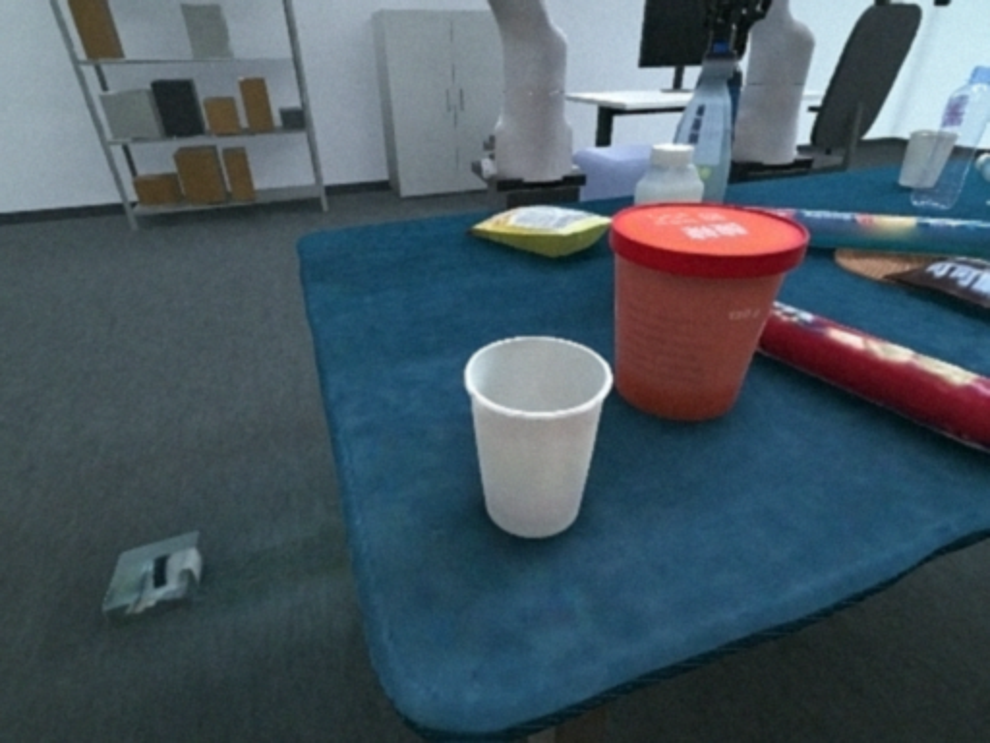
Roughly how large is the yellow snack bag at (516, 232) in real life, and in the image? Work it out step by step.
Actual size: about 18.6 cm
Opposite edges: (464, 232), (602, 232)
Apparent size = 602 - 464 = 138 px
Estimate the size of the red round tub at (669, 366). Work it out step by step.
Actual size: about 8.8 cm
Opposite edges: (615, 333), (755, 348)
Apparent size = sqrt((755 - 615)^2 + (348 - 333)^2) = 141 px
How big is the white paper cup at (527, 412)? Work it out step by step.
Actual size: about 10.2 cm
Opposite edges: (498, 526), (548, 336)
Apparent size = sqrt((548 - 498)^2 + (526 - 336)^2) = 196 px
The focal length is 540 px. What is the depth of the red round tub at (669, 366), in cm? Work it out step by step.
Distance = focal length * actual size / apparent size = 540 * 8.8 / 141 = 33.7 cm
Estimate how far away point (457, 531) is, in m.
0.281
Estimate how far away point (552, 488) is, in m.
0.255
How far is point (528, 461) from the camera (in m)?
0.244
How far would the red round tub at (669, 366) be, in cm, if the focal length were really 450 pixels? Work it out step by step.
Distance = focal length * actual size / apparent size = 450 * 8.8 / 141 = 28.1 cm
